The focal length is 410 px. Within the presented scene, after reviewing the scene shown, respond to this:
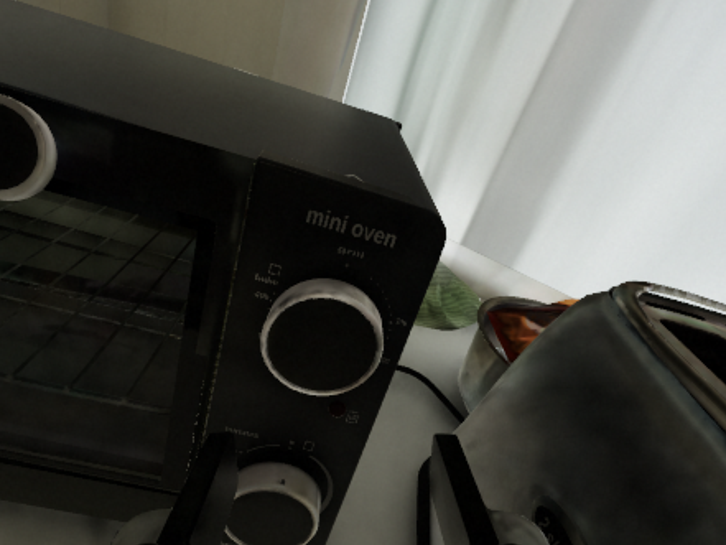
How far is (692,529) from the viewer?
0.360 ft

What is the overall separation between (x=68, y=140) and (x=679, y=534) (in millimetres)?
211

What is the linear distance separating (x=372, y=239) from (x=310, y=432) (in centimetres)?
8.9

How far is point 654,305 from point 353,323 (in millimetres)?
152

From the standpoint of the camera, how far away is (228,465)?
0.375 ft

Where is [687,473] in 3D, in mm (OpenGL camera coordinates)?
(90, -57, -117)

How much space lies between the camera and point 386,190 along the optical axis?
145 millimetres

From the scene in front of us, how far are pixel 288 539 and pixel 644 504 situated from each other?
0.13 metres

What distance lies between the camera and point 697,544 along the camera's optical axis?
4.23 inches

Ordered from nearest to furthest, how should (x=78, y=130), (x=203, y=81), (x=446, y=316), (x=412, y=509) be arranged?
1. (x=78, y=130)
2. (x=203, y=81)
3. (x=412, y=509)
4. (x=446, y=316)

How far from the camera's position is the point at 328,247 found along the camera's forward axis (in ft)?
0.47

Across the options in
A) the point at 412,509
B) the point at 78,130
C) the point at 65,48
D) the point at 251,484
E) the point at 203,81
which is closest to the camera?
the point at 78,130

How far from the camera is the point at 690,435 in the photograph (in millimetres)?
123

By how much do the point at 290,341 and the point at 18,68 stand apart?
0.13 meters

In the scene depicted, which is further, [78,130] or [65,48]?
[65,48]

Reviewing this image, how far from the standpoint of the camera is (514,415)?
0.20 meters

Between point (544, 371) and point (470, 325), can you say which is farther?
point (470, 325)

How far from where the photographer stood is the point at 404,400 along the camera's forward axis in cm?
34.7

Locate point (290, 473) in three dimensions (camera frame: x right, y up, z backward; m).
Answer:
(-0.031, -0.084, -0.165)

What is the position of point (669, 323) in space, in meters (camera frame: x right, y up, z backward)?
(0.135, -0.023, -0.187)

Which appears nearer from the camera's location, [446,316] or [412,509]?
[412,509]

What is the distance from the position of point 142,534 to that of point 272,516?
0.09 metres

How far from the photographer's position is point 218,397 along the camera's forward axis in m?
0.16
